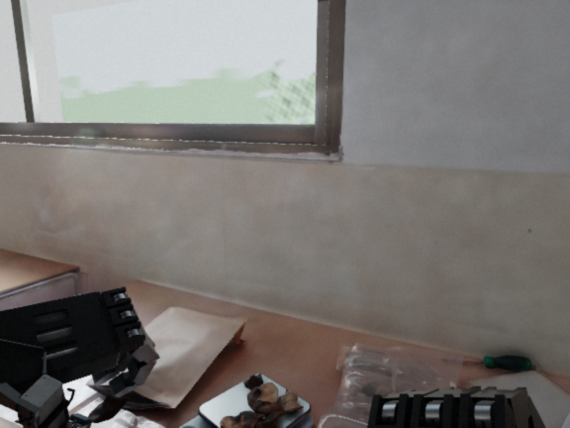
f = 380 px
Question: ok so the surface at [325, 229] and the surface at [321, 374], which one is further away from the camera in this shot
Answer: The surface at [325, 229] is further away.

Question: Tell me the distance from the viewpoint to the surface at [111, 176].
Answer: 114.7 centimeters from the camera.

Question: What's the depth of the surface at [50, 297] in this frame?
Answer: That's 118.8 centimeters.

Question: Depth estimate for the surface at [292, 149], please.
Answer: Looks like 85.6 centimeters.

